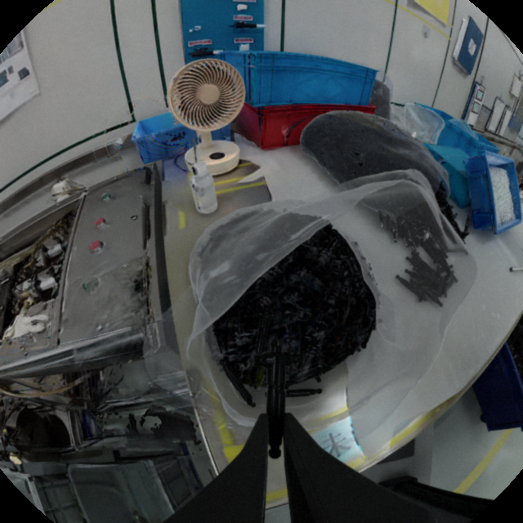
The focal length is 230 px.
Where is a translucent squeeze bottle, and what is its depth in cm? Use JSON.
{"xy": [207, 189], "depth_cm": 32.0}
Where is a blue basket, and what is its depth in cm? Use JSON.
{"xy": [478, 205], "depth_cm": 32.0}
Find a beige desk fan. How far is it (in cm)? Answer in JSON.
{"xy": [208, 95], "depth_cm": 29.2}
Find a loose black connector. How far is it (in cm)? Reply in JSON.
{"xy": [275, 384], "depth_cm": 8.5}
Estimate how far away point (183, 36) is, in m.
0.367
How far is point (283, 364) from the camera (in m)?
0.089
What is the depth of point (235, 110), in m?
0.333
